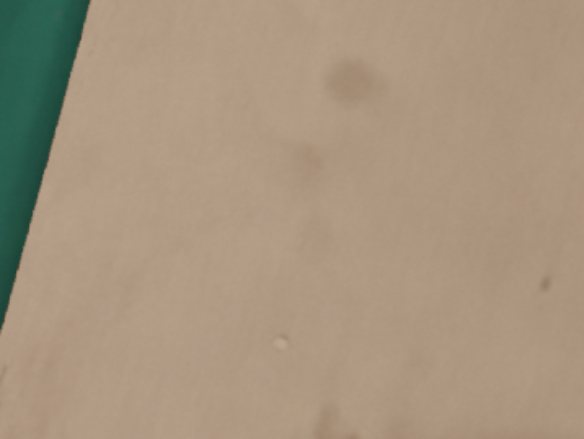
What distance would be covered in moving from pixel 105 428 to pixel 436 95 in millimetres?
120

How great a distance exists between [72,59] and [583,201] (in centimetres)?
14.0

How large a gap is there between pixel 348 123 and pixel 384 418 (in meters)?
0.077

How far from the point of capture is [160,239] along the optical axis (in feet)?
2.994

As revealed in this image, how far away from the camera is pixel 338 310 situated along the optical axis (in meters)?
0.902

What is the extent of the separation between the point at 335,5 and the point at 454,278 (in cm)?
7.8

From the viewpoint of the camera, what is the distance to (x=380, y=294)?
90.1 cm

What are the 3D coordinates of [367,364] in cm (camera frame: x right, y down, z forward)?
(1.9, 3.7, 89.9)

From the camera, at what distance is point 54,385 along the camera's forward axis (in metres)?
0.911

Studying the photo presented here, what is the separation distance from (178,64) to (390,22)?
56 mm

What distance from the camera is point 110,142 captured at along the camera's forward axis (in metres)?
0.919

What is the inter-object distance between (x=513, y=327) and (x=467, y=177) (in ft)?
0.133

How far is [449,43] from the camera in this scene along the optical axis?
90.9 centimetres

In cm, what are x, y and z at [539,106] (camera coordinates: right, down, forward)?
(6.3, -2.9, 90.3)

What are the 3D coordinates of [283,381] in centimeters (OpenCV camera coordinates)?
(-0.2, 4.1, 90.2)

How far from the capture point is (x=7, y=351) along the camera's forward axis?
914 millimetres

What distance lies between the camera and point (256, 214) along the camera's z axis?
910mm

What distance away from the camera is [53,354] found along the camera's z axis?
912 mm
